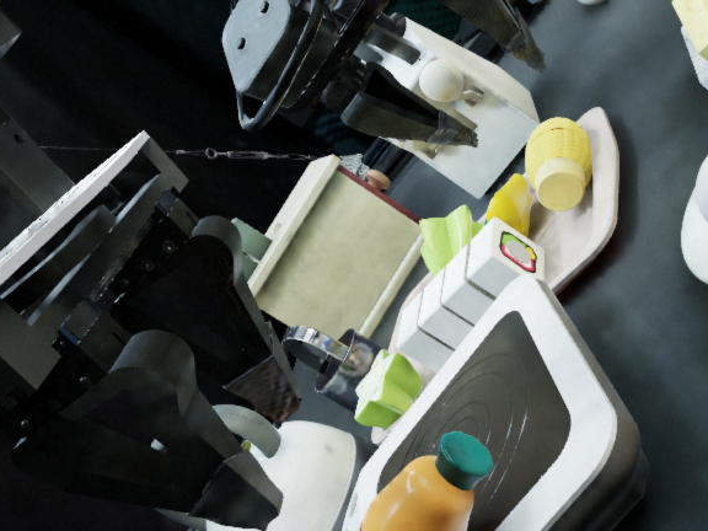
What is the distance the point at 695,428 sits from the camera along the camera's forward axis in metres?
0.27

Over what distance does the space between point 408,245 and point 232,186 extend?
45.1 centimetres

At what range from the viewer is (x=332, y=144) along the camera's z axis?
121.0 centimetres

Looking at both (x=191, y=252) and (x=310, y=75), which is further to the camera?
(x=310, y=75)

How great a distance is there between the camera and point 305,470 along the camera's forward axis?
19.12 inches

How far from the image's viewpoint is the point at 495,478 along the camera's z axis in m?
0.29

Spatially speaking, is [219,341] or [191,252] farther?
[219,341]

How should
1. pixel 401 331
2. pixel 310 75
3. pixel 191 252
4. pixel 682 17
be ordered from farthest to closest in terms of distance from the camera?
pixel 401 331 > pixel 682 17 > pixel 310 75 > pixel 191 252

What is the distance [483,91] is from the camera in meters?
0.57

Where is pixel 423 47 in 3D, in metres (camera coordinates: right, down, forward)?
(0.048, -0.150, 0.550)

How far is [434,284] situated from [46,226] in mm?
293

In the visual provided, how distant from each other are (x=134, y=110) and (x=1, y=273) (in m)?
0.92

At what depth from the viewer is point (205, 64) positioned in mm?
1171

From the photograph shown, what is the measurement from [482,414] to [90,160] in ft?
2.46

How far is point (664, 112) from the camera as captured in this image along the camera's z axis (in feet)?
1.39

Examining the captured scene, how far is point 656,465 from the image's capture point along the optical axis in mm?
274

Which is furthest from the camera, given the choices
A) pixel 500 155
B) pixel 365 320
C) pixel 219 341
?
pixel 365 320

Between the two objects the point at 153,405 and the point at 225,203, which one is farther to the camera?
the point at 225,203

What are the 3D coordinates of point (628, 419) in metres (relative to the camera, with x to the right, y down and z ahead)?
(0.088, 0.049, 0.254)

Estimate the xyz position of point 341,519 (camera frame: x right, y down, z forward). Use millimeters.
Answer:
(-8, 151, 476)

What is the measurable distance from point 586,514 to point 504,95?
1.269 ft

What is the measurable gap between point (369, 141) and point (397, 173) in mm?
219

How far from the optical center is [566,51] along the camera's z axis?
0.65 metres
